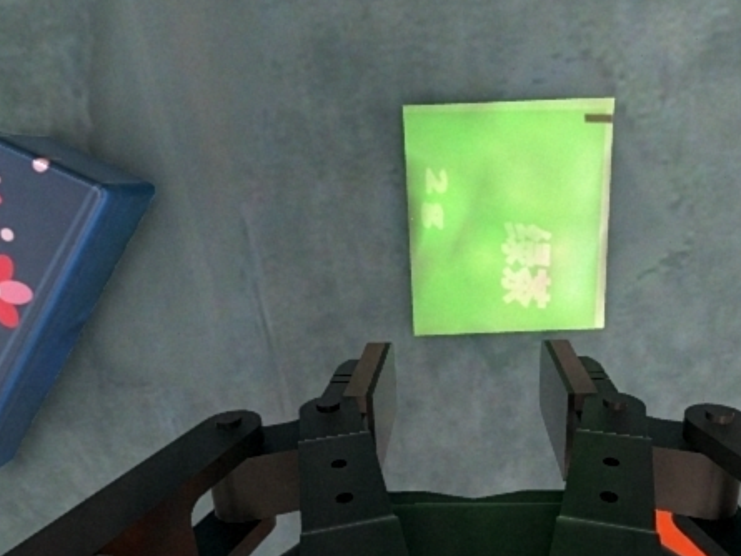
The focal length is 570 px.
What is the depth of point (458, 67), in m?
0.232
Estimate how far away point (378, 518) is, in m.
0.074
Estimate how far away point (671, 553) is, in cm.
7.6
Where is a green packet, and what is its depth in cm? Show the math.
Pixel: (493, 248)
Opposite edges: (508, 101), (517, 331)
Span in the image = sqrt((517 - 508)^2 + (331 - 101)^2) = 230 px
Physical span ≈ 9.7 cm
Distance = focal length * physical span / span in the image = 570 * 9.7 / 230 = 24.0 cm
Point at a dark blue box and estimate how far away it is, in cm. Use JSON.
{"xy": [79, 315], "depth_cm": 25.1}
